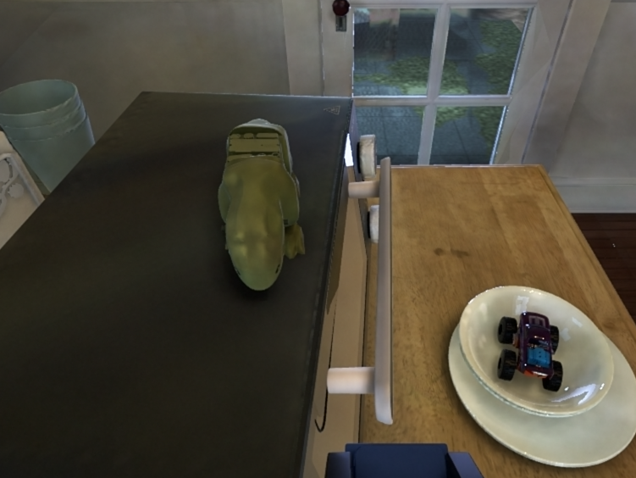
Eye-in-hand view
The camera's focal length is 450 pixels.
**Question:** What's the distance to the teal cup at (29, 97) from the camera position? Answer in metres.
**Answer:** About 0.582m.

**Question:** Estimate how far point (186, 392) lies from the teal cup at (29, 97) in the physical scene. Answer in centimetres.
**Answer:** About 52.7cm.

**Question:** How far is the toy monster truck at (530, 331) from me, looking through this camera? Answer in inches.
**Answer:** About 15.6in.

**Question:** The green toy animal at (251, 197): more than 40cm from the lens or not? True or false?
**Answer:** False.

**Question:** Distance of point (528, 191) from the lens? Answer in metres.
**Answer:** About 0.641m.

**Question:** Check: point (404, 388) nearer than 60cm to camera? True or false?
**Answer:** True.

